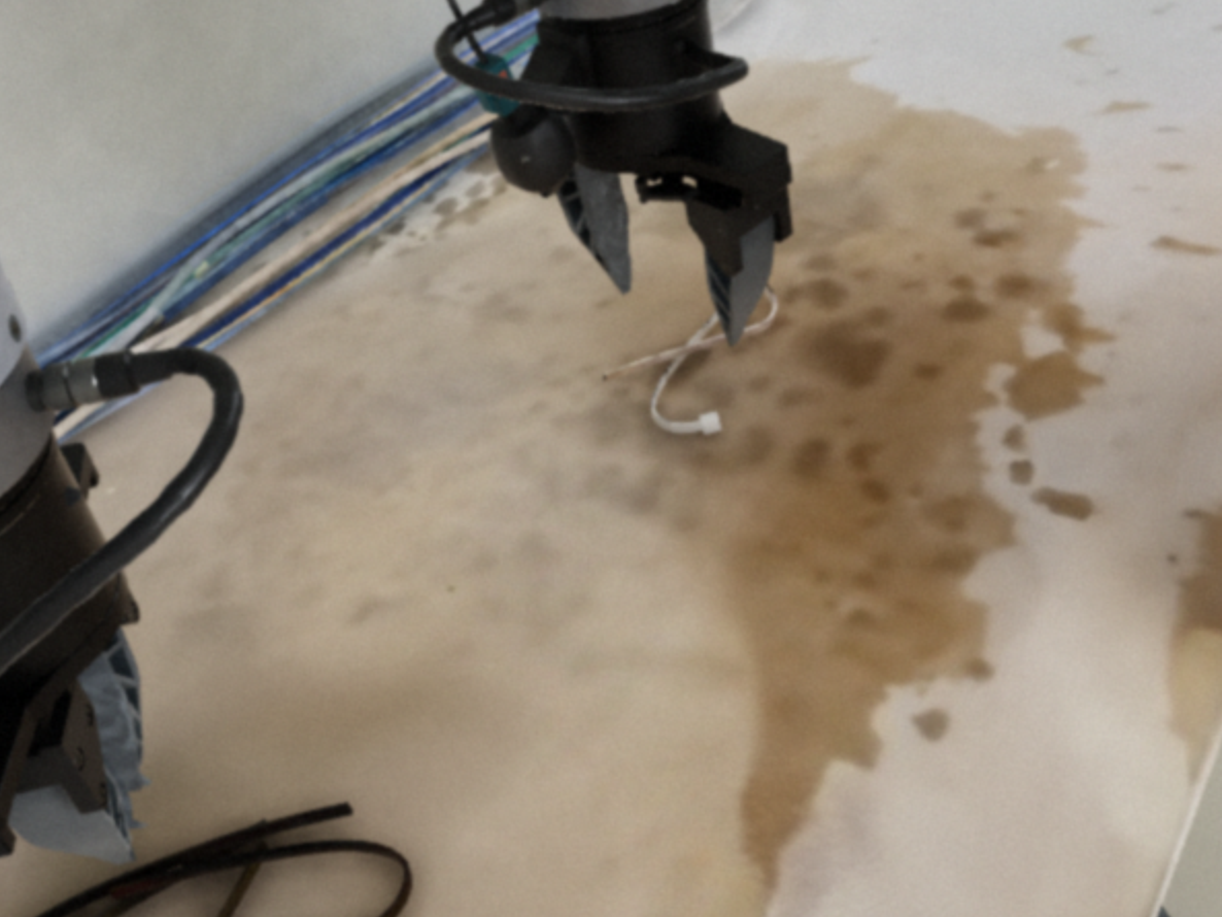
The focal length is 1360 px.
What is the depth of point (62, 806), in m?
0.387
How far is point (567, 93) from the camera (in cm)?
45.6
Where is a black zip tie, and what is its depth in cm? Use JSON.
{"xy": [56, 911], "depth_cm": 46.3}
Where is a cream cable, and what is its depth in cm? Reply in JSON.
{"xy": [186, 332], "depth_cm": 72.3}
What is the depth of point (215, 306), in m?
0.736
